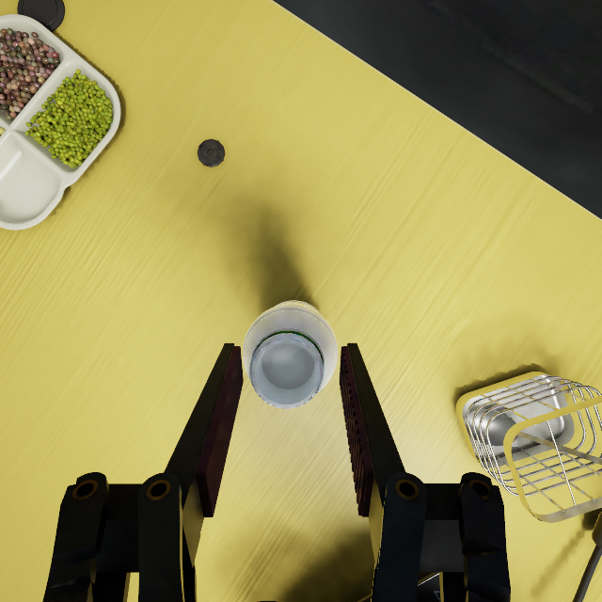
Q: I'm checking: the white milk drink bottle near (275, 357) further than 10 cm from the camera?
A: Yes
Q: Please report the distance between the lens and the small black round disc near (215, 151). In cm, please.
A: 35.3 cm from the camera.
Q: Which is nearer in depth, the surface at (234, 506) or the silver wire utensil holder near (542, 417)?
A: The silver wire utensil holder near (542, 417) is nearer the lens.
